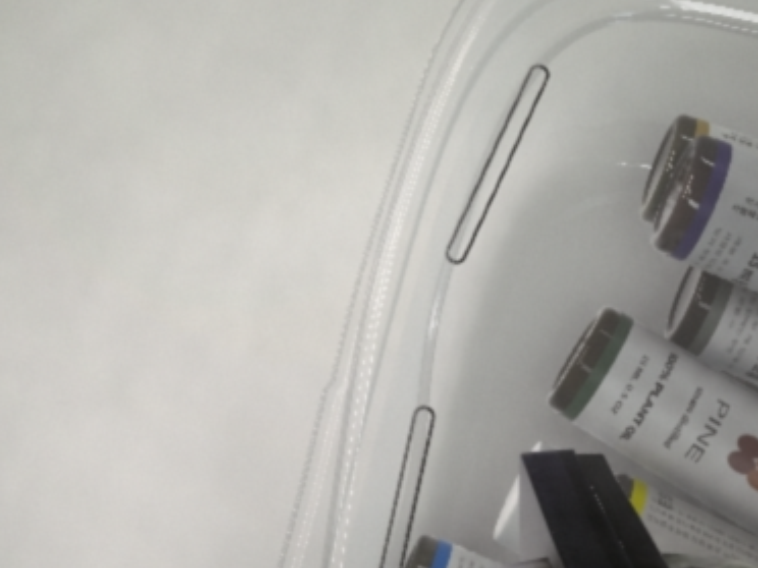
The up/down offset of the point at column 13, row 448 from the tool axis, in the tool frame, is 2 cm down.
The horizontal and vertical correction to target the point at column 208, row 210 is 6 cm left and 2 cm up.
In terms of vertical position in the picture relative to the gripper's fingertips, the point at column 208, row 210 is further up.
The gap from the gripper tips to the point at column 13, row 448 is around 13 cm.
